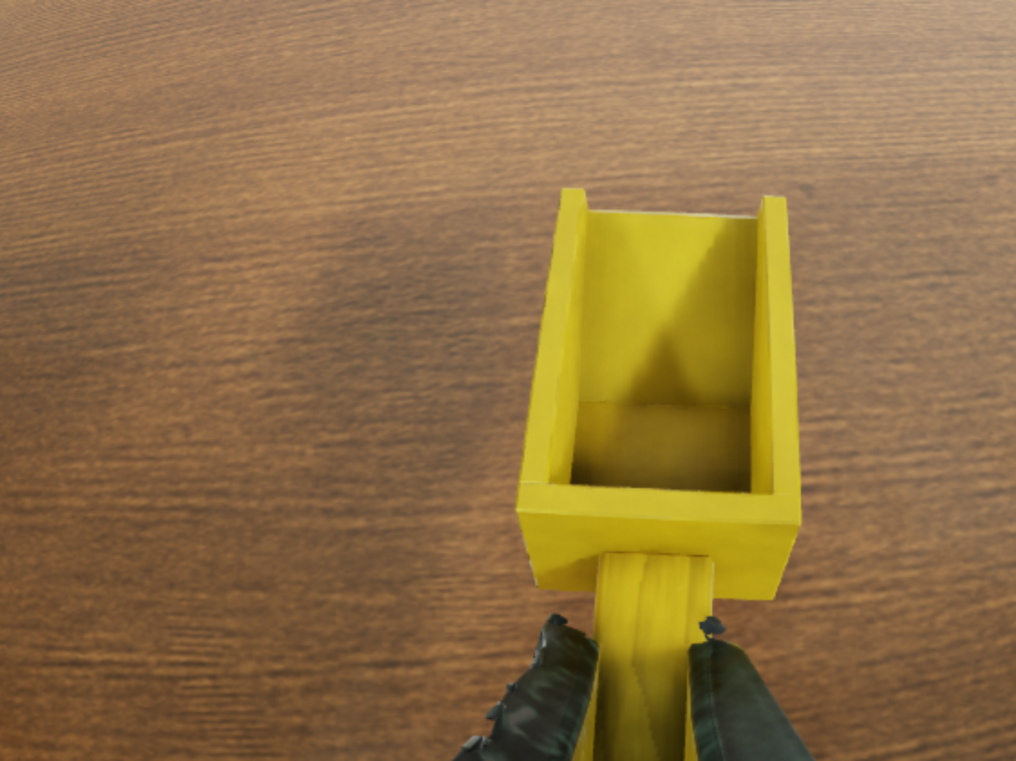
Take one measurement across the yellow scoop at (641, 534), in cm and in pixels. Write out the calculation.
Actual size: about 2.8 cm
Endpoints: (520, 530), (795, 540)
Apparent size = sqrt((795 - 520)^2 + (540 - 530)^2) = 275 px
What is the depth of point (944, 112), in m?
0.21
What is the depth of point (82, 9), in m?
0.25
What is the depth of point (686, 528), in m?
0.09
